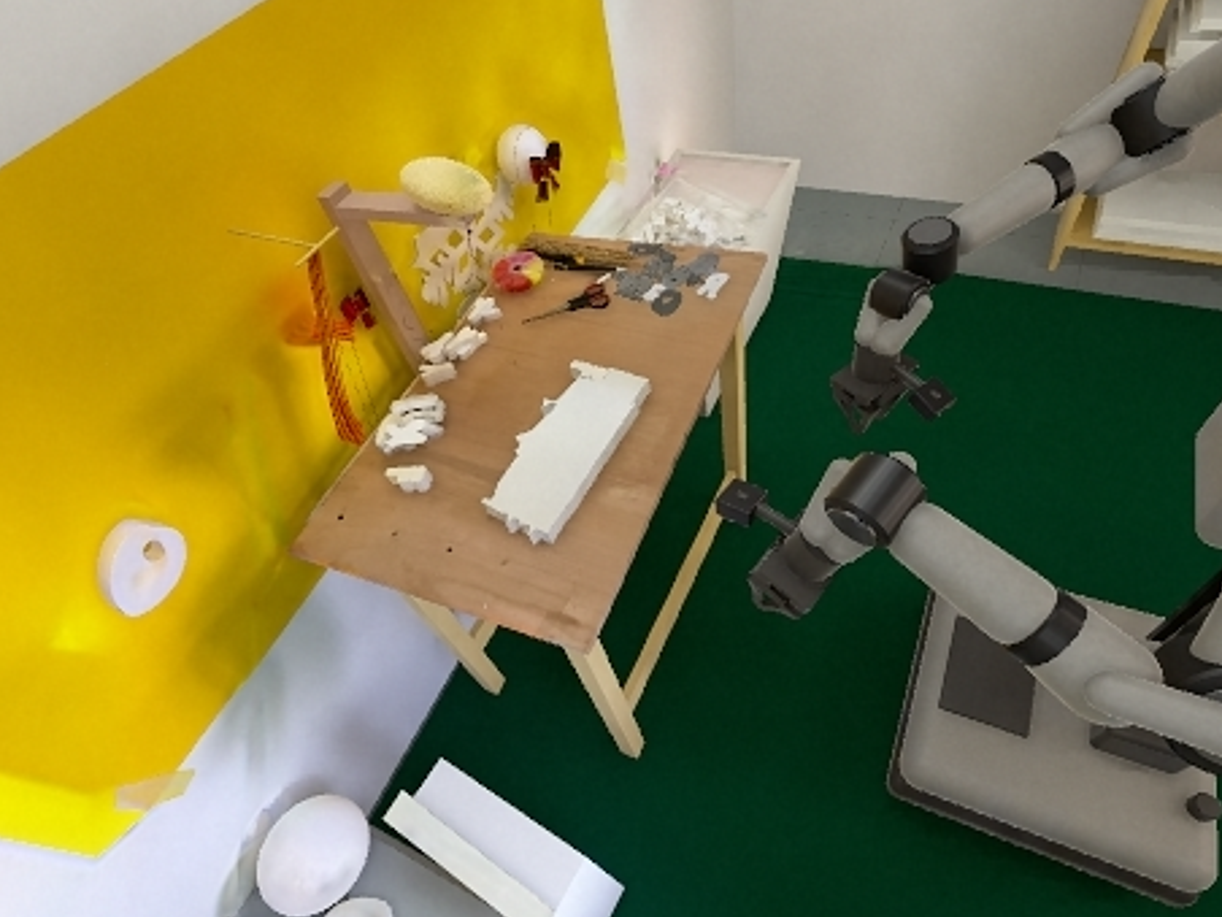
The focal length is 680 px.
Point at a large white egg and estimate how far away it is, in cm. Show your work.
Pixel: (325, 842)
Endpoints: (278, 821), (348, 890)
Size in pixels = √((348 − 278)² + (890 − 821)²) = 98 px
Real size ≈ 16.9 cm
Distance from the camera = focal length × real size ÷ size in pixels = 680 × 16.9 ÷ 98 = 117.3 cm
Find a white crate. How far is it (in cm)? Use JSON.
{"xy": [771, 225], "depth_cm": 191.2}
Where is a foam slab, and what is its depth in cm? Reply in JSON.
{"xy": [569, 466], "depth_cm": 97.3}
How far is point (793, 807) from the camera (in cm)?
136.2
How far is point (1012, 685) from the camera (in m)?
1.237
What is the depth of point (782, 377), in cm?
205.3
